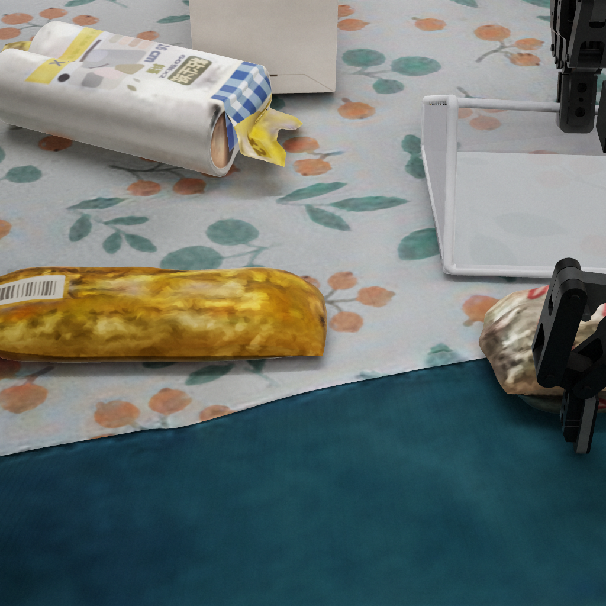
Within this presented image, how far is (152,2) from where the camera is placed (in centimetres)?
113.5

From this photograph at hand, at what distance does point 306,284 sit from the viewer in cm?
79.8

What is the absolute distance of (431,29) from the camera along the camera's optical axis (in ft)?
3.62

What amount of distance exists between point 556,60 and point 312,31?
16.8 cm

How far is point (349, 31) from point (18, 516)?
550 millimetres

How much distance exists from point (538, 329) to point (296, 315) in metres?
0.14

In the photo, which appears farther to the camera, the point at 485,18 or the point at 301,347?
the point at 485,18

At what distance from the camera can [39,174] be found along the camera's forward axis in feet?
3.03

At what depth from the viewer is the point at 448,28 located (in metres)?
1.10

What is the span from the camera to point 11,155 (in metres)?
0.94

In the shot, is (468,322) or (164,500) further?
(468,322)

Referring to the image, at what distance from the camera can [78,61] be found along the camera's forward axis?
37.35 inches

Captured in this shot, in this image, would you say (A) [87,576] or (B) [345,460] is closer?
(A) [87,576]

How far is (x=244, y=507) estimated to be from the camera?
68.5 centimetres

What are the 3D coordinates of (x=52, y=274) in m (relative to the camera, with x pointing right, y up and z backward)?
(-0.138, 0.015, -0.785)

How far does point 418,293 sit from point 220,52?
262 millimetres

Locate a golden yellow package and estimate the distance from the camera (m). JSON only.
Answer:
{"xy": [287, 310], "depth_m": 0.769}

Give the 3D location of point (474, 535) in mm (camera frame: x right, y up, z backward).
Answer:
(81, -110, -672)
